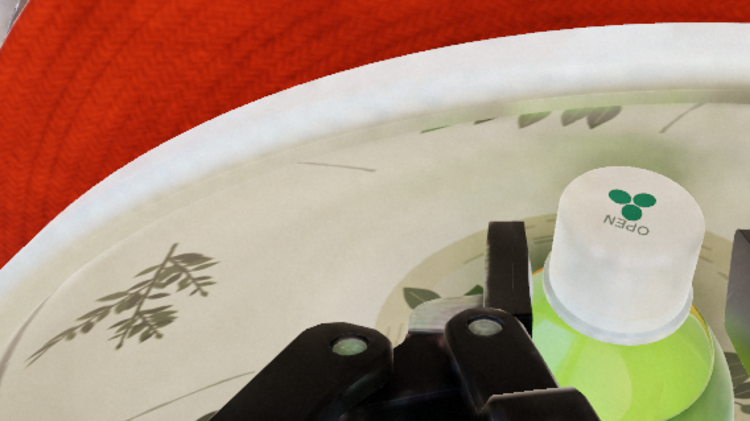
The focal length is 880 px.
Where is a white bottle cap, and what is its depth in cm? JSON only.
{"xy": [633, 271], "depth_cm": 16.9}
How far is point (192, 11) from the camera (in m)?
0.191
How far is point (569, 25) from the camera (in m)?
0.193
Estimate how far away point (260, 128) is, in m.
0.124
